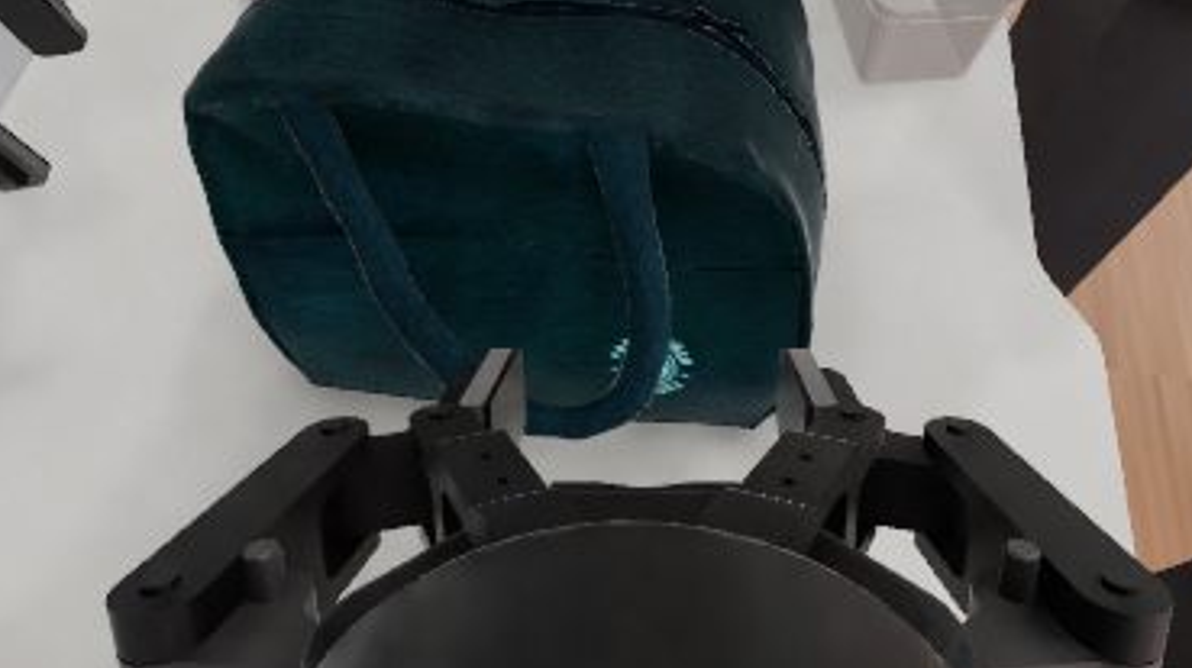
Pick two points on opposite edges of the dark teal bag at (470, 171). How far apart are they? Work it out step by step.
True size: about 22.3 cm
Endpoints: (197, 171), (826, 171)
Size in pixels = 826 - 197 = 629 px
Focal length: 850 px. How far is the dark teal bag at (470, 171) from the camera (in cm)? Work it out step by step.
Depth = focal length * true size / size in pixels = 850 * 22.3 / 629 = 30.1 cm
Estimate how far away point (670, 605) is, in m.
0.07
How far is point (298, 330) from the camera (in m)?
0.35
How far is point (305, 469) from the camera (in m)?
0.14
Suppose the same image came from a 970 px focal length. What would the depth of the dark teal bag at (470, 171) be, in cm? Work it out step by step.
Depth = focal length * true size / size in pixels = 970 * 22.3 / 629 = 34.4 cm
